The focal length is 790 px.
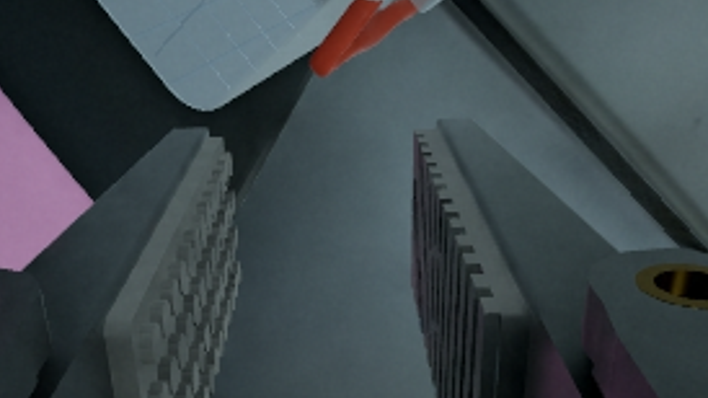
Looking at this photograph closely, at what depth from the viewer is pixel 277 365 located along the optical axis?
0.75 m

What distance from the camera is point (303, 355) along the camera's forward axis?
28.69 inches

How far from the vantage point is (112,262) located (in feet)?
0.20

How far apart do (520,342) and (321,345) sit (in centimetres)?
67.1

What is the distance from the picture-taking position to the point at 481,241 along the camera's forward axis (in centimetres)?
6.7

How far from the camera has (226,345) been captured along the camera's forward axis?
0.75 metres

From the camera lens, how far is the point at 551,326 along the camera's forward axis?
0.167ft

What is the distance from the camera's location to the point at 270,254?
2.155 feet

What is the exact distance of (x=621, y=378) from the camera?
40mm

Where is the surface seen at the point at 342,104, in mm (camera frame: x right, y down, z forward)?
(-9, -61, 550)

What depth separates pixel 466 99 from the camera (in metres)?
0.53

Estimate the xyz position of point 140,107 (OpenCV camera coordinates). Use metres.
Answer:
(-0.070, -0.029, 0.262)

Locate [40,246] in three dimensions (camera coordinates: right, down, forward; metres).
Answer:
(-0.082, 0.013, 0.200)
